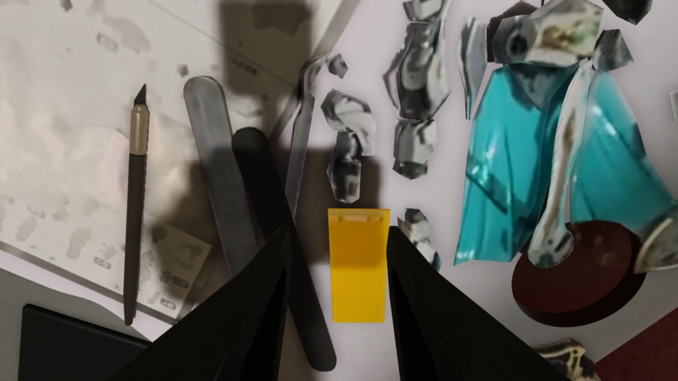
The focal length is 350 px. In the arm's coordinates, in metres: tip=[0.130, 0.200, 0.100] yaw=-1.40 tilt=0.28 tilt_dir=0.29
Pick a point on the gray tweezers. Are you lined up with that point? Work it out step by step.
Gray tweezers: at (293, 175)
Where the gripper would land: (343, 176)
Offset right in the image ≈ -0.028 m
Offset up in the image ≈ 0.000 m
Image right, in the arm's axes = (cos(yaw), sin(yaw)) = (cos(-1.40), sin(-1.40)) = (0.170, -0.985)
Image up, in the arm's axes = (-sin(yaw), cos(yaw)) = (0.985, 0.170)
Move = offset right × image right + offset up × image up = -0.028 × (0.170, -0.985) + 0.000 × (0.985, 0.170) = (-0.005, 0.028) m
Goal = tip + move = (0.130, 0.200) + (-0.005, 0.028) = (0.125, 0.228) m
Length of the move = √((-0.005)² + 0.028²) = 0.028 m
Lined up (within 0.02 m)? 0.028 ≥ 0.02, so no
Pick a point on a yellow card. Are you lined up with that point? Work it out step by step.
Yellow card: at (366, 238)
Where the gripper would land: (343, 176)
Offset right in the image ≈ 0.014 m
Offset up in the image ≈ -0.042 m
Image right, in the arm's axes = (cos(yaw), sin(yaw)) = (cos(-1.40), sin(-1.40)) = (0.170, -0.985)
Image up, in the arm's axes = (-sin(yaw), cos(yaw)) = (0.985, 0.170)
Move = offset right × image right + offset up × image up = 0.014 × (0.170, -0.985) + (-0.042) × (0.985, 0.170) = (-0.039, -0.021) m
Goal = tip + move = (0.130, 0.200) + (-0.039, -0.021) = (0.091, 0.179) m
Length of the move = √((-0.039)² + (-0.021)²) = 0.044 m
Lined up (within 0.02 m)? 0.044 ≥ 0.02, so no
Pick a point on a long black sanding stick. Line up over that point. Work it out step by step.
Long black sanding stick: at (320, 347)
Where the gripper would land: (343, 176)
Offset right in the image ≈ -0.016 m
Offset up in the image ≈ -0.127 m
Image right, in the arm's axes = (cos(yaw), sin(yaw)) = (cos(-1.40), sin(-1.40)) = (0.170, -0.985)
Image up, in the arm's axes = (-sin(yaw), cos(yaw)) = (0.985, 0.170)
Move = offset right × image right + offset up × image up = -0.016 × (0.170, -0.985) + (-0.127) × (0.985, 0.170) = (-0.128, -0.006) m
Goal = tip + move = (0.130, 0.200) + (-0.128, -0.006) = (0.002, 0.194) m
Length of the move = √((-0.128)² + (-0.006)²) = 0.128 m
Lined up before moving (within 0.02 m)? 0.128 ≥ 0.02, so no
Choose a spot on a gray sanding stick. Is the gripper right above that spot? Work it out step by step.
Gray sanding stick: at (210, 93)
Where the gripper would land: (343, 176)
Offset right in the image ≈ -0.069 m
Offset up in the image ≈ 0.044 m
Image right, in the arm's axes = (cos(yaw), sin(yaw)) = (cos(-1.40), sin(-1.40)) = (0.170, -0.985)
Image up, in the arm's axes = (-sin(yaw), cos(yaw)) = (0.985, 0.170)
Move = offset right × image right + offset up × image up = -0.069 × (0.170, -0.985) + 0.044 × (0.985, 0.170) = (0.032, 0.075) m
Goal = tip + move = (0.130, 0.200) + (0.032, 0.075) = (0.162, 0.275) m
Length of the move = √(0.032² + 0.075²) = 0.082 m
Lined up (within 0.02 m)? 0.082 ≥ 0.02, so no
